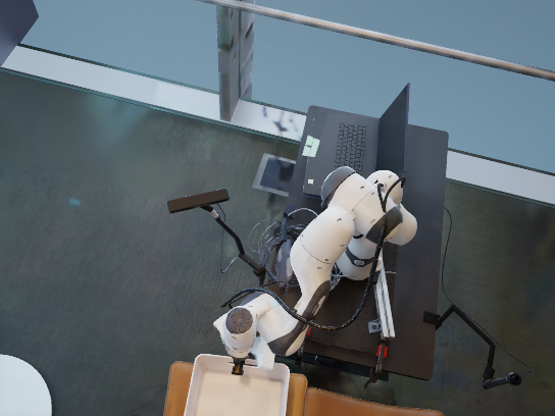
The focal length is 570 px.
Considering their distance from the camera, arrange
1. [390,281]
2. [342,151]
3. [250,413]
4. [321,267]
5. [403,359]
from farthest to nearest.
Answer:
[342,151] → [390,281] → [403,359] → [250,413] → [321,267]

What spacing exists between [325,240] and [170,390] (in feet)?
2.742

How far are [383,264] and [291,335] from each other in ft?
2.273

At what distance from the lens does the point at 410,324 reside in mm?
1983

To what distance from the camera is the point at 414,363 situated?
1916 mm

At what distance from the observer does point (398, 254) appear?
83.38 inches

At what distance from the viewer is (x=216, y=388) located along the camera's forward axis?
1.836m

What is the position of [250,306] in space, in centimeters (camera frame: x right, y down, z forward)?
(-7.0, 25.5, 147.3)

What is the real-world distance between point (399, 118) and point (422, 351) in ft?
2.685

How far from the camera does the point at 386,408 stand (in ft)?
6.123

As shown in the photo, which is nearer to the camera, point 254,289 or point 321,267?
point 321,267

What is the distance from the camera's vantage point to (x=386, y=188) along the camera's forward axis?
1.438 meters

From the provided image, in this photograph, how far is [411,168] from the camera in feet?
7.602

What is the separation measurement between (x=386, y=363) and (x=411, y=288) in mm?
297

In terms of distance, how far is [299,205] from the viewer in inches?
86.49

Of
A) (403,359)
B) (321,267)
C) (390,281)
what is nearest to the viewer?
(321,267)

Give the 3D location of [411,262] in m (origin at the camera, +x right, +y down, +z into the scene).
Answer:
(0.492, 0.200, 2.104)

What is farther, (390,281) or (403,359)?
(390,281)

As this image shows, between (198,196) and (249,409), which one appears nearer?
(198,196)

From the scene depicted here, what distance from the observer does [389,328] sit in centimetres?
192.0

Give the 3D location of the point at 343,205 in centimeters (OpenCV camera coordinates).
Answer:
(15.9, -0.6, 137.7)

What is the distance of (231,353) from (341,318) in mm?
540

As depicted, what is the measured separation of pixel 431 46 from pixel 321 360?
1433mm
